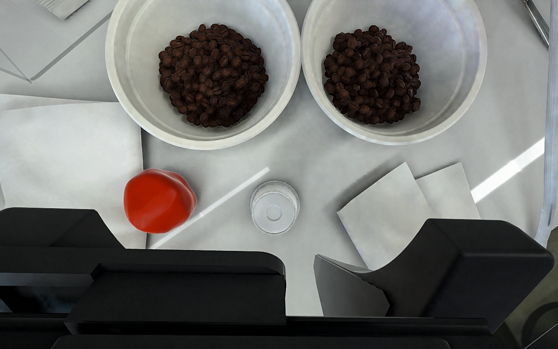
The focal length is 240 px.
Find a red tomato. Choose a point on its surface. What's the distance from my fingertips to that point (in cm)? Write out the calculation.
Where the fingertips would meet: pixel (266, 258), depth ≈ 15.6 cm
Red tomato: pixel (146, 200), depth ≈ 18.8 cm
Ahead = object depth - fingertip depth = 18.8 - 15.6 = 3.2 cm
Right of the fingertips ≈ -9.7 cm
Down from the fingertips ≈ -3.5 cm
Straight-line distance = √(ahead² + right² + down²) = √(3.2² + (-9.7)² + (-3.5)²) = 10.8 cm
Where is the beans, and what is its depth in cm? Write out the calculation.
Location: (340, 100)
Opposite edges: (332, 96), (355, 84)
Span in the image = √((355 - 332)² + (96 - 84)²) = 26 px
Physical span ≈ 2.5 cm
Depth = focal length · physical span / span in the image = 240 · 2.5 / 26 = 23.1 cm
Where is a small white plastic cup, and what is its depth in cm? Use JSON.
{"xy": [274, 201], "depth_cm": 19.5}
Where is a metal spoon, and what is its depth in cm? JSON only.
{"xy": [538, 18], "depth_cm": 24.6}
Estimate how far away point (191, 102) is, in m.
0.220
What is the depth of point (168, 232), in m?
0.240
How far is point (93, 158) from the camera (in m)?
0.216
